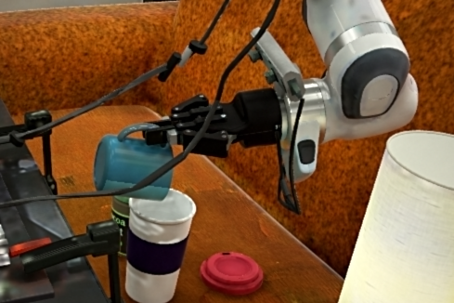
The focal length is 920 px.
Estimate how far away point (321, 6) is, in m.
1.163
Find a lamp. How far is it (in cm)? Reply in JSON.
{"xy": [391, 287], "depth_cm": 93.5}
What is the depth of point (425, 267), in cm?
90.8
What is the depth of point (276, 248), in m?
1.490
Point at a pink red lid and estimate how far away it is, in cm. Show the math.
Location: (227, 266)
Edges: (199, 273), (262, 273)
Size in the image = 262 − 199 = 63 px
Real size ≈ 9.5 cm
Distance from the camera = focal length × real size / size in the image = 920 × 9.5 / 63 = 138.7 cm
